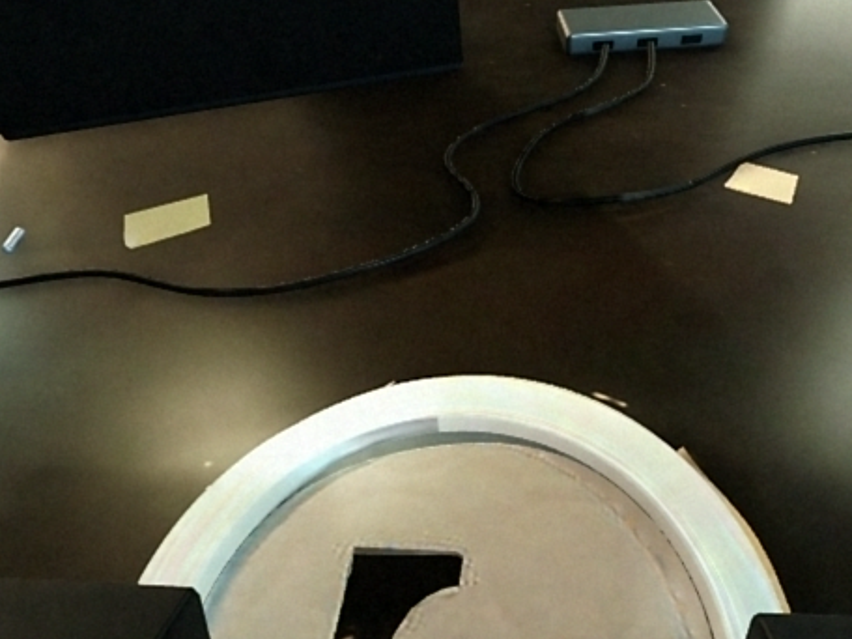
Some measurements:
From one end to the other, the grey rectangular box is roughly 111 mm.
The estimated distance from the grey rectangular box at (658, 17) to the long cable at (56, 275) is 397 mm.
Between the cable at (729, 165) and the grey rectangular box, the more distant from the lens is the grey rectangular box.
